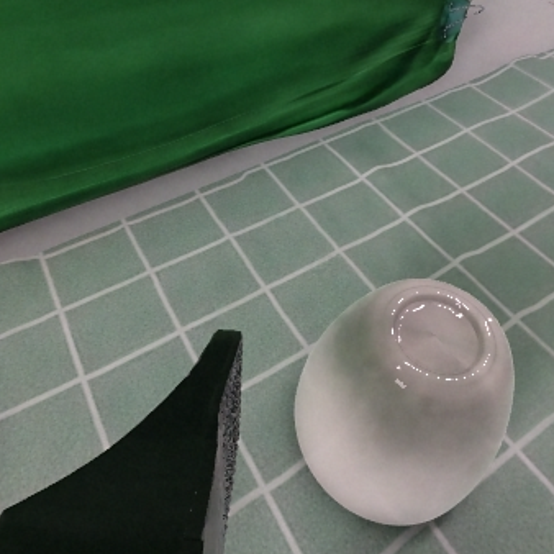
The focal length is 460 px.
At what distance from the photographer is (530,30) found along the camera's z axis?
1.321 ft

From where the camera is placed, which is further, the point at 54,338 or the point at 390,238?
the point at 390,238

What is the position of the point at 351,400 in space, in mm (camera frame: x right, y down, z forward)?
(22, 37, 145)

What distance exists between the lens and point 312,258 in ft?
0.812

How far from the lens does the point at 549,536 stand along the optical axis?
18.1cm

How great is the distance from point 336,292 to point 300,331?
2.9 cm

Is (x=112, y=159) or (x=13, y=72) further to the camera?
(x=112, y=159)

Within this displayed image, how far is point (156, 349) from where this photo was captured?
0.214 meters

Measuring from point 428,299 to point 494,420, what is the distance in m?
0.037

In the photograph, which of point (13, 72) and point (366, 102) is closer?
point (13, 72)

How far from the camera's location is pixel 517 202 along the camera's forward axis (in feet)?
0.907

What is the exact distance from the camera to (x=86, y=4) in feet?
0.640

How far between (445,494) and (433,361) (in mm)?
48

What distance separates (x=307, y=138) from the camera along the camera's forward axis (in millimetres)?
305

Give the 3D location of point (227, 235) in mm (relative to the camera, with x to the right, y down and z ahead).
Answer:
(-28, -24, 254)

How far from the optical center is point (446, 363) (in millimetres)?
136

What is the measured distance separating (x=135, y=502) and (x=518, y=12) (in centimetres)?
52.7
